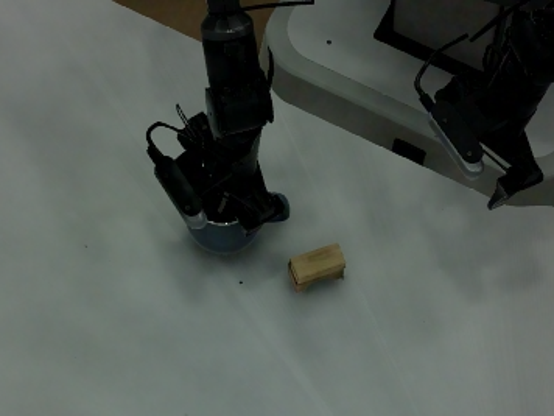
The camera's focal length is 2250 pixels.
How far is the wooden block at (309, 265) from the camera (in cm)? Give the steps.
True span ≈ 6.2 cm
Endpoints: (292, 271), (342, 255)
Span in the image = √((342 − 292)² + (271 − 255)²) = 52 px
Distance from the camera = focal length × true span / span in the image = 2250 × 6.2 / 52 = 268.3 cm
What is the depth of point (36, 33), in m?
2.81
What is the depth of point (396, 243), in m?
2.72
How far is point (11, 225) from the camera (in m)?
2.72
